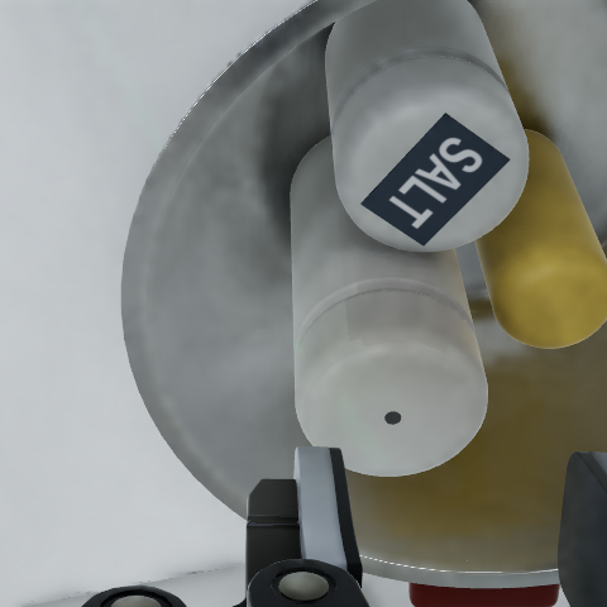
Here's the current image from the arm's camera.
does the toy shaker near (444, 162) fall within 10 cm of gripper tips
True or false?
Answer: True.
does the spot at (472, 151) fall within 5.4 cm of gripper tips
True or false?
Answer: False.
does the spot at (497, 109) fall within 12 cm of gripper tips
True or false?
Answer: True.
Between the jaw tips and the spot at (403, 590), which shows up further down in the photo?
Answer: The spot at (403, 590).
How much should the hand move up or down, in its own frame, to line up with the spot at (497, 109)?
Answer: Up by 5.4 cm.
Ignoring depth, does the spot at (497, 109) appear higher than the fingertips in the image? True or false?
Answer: True.
